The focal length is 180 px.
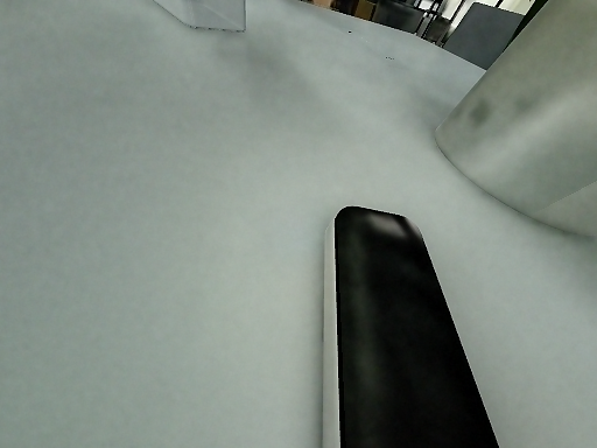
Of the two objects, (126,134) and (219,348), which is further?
(126,134)

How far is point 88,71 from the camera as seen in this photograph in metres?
0.154

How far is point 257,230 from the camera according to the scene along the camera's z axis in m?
0.100

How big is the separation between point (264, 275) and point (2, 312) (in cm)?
8.7

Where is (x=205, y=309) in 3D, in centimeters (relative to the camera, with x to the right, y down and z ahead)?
(-3.7, 3.5, 7.4)

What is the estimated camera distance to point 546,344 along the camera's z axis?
0.313 feet

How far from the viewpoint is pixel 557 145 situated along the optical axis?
132 mm

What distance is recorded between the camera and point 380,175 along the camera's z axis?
15.4 cm

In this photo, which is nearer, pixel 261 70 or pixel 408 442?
pixel 408 442

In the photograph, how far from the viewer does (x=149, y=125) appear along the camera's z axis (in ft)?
0.429

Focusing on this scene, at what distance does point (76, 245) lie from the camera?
0.255 feet

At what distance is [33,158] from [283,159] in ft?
0.451

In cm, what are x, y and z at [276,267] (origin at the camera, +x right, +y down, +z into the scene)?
(-1.1, 2.1, 9.0)

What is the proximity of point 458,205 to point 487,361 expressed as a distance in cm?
11.2

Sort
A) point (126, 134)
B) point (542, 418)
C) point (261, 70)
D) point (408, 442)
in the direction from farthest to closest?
point (261, 70), point (126, 134), point (542, 418), point (408, 442)

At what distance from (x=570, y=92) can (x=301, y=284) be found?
219 mm

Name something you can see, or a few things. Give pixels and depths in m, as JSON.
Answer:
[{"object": "black rectangular box", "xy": [429, 396], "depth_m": 0.055}]

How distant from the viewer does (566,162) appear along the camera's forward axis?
0.133 meters
